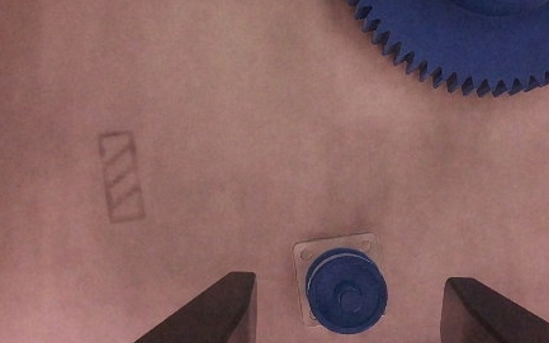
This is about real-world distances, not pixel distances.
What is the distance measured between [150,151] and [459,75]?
0.213 ft

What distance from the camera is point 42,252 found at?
0.149 m

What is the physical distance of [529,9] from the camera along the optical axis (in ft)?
0.445

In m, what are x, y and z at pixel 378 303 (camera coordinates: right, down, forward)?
(0.018, 0.023, 0.121)

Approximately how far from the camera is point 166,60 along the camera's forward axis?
5.91 inches

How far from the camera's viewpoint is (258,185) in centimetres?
14.8

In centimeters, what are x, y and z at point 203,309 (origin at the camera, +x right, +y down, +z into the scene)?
(-0.9, 1.8, 9.0)

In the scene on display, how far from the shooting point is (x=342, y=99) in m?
0.148

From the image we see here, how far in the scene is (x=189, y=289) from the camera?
148mm

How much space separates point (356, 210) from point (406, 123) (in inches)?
0.83

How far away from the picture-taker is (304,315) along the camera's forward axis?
145mm

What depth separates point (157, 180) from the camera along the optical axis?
149mm
